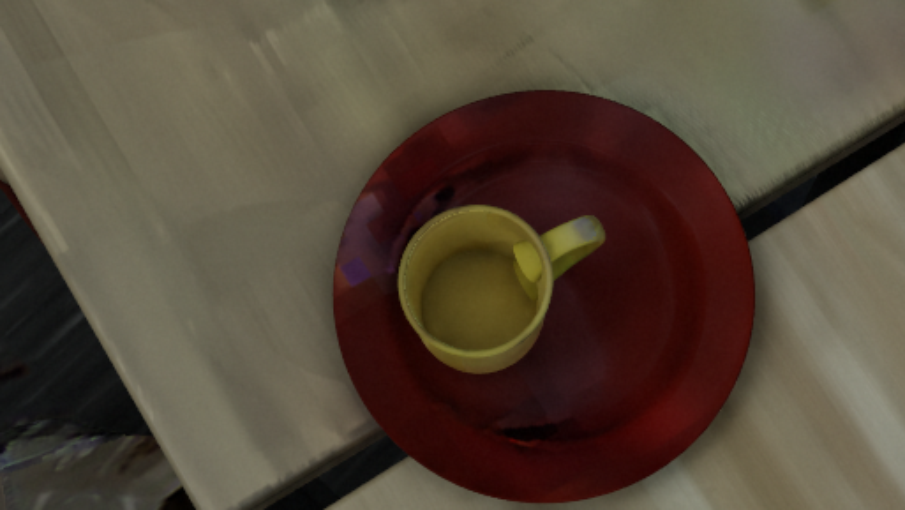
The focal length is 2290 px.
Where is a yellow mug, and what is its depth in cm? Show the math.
Position in the image: (463, 302)
Endpoints: (423, 224), (546, 308)
Span in pixels = sqrt((546 - 423)^2 + (308 - 224)^2) = 149 px
Actual span: about 8.8 cm
Depth = focal length * actual span / span in pixels = 2290 * 8.8 / 149 = 135.2 cm
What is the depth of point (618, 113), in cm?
143.8
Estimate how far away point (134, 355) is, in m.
1.431
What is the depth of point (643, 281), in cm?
143.4
